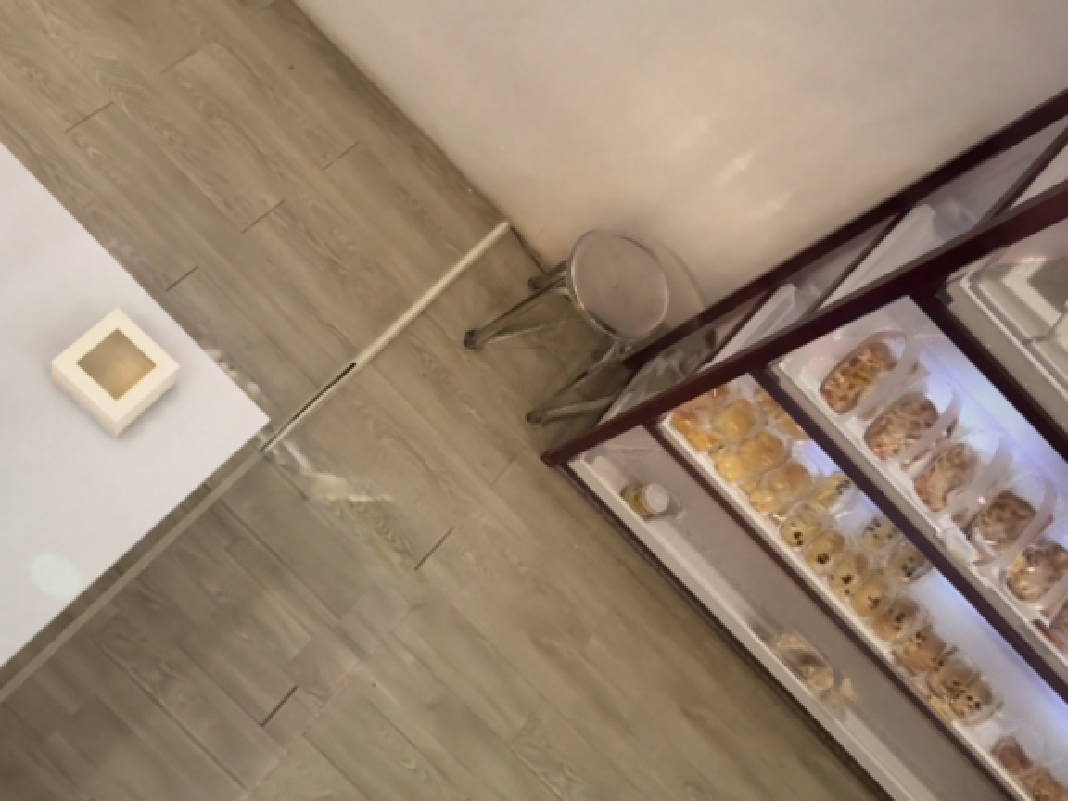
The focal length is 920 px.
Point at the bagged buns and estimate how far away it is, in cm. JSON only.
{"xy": [829, 544], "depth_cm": 207.9}
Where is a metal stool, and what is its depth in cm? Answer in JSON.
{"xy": [635, 277], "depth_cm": 222.0}
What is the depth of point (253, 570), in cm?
216.8
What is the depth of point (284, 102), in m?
2.573
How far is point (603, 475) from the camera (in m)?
2.485
